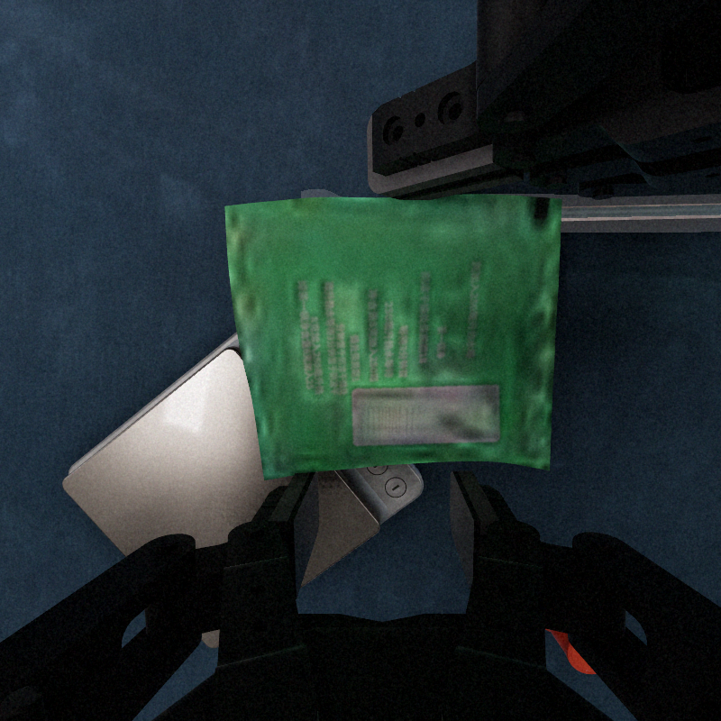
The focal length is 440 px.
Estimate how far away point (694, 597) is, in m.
0.082
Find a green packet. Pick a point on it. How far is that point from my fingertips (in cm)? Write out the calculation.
Where the fingertips would meet: at (384, 504), depth ≈ 14.7 cm
Green packet: at (451, 319), depth ≈ 13.2 cm
Forward = object depth - fingertip depth = 13.2 - 14.7 = -1.5 cm
Right of the fingertips ≈ 2.0 cm
Down from the fingertips ≈ -6.0 cm
Total distance = √(forward² + right² + down²) = √((-1.5)² + 2.0² + (-6.0)²) = 6.5 cm
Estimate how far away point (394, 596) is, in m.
0.208
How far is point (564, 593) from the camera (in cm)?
9.7
